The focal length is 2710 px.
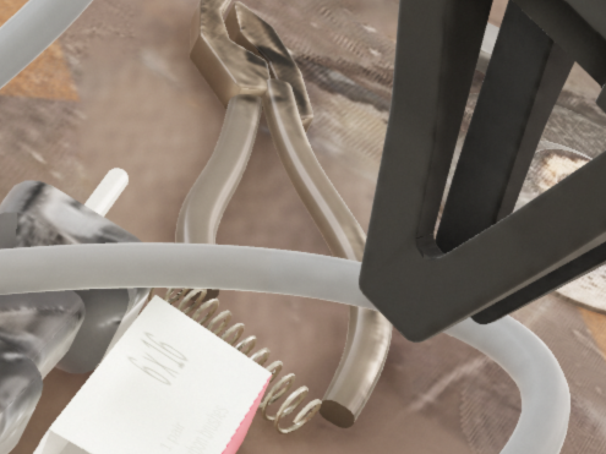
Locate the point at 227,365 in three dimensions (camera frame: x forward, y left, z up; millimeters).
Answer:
(533, 15, -27)

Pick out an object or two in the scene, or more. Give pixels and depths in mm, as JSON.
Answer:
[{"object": "pliers", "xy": [251, 48], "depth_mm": 652}, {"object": "coil spring", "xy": [263, 404], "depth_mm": 551}]

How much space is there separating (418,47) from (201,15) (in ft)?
0.777

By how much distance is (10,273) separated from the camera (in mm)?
504

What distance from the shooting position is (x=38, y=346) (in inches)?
20.01

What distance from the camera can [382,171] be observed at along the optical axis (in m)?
0.432

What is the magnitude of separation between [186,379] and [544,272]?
123 millimetres

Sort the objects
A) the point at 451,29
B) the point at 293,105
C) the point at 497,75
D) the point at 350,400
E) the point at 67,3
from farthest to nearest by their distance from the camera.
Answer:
1. the point at 293,105
2. the point at 350,400
3. the point at 67,3
4. the point at 497,75
5. the point at 451,29

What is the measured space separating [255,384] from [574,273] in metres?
0.105

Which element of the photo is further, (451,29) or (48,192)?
(48,192)

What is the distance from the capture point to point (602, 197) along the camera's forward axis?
1.316 ft

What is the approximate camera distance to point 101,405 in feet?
1.668

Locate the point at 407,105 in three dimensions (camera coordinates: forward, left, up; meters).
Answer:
(0.425, -0.016, 0.019)

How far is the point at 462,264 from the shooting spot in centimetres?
42.6

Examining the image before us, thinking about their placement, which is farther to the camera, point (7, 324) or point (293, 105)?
point (293, 105)

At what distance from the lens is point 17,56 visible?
0.499 m

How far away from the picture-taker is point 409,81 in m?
0.422

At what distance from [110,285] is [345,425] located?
0.072 m
